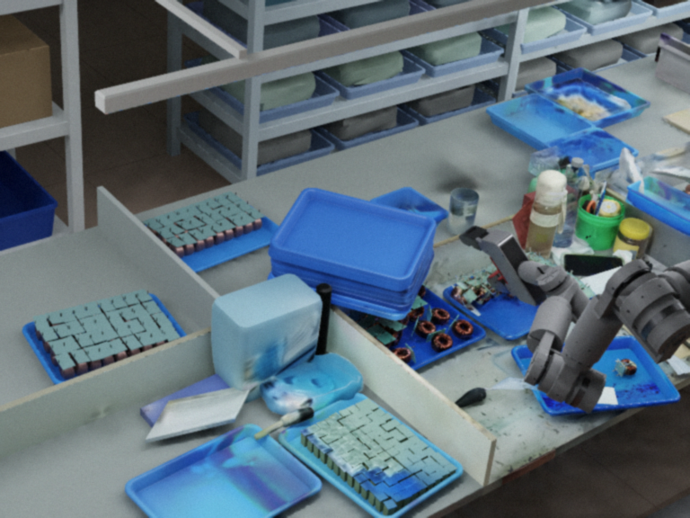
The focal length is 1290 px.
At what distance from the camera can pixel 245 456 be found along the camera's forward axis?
2.676 metres

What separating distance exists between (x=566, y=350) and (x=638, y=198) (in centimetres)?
105.1

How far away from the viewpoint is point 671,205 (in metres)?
3.517

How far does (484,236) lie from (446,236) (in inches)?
18.55

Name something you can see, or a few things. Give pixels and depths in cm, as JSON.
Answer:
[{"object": "blue plastic bag", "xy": [291, 392], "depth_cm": 277.7}]

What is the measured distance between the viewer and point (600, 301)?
7.580ft

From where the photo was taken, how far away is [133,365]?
2726mm

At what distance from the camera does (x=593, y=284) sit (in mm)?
3321

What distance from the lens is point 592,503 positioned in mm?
3708

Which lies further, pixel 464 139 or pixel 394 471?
pixel 464 139

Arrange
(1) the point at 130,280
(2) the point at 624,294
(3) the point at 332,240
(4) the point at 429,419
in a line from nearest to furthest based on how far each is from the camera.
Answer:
(2) the point at 624,294, (4) the point at 429,419, (3) the point at 332,240, (1) the point at 130,280

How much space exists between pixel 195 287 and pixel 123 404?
0.362m

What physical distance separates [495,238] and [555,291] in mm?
245

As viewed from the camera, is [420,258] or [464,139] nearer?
[420,258]

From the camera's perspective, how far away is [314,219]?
3010 millimetres

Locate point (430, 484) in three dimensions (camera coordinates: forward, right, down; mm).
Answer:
(2605, 173, 455)

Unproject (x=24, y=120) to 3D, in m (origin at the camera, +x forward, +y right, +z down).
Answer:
(4.107, -1.020, -0.442)

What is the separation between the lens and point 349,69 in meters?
4.961
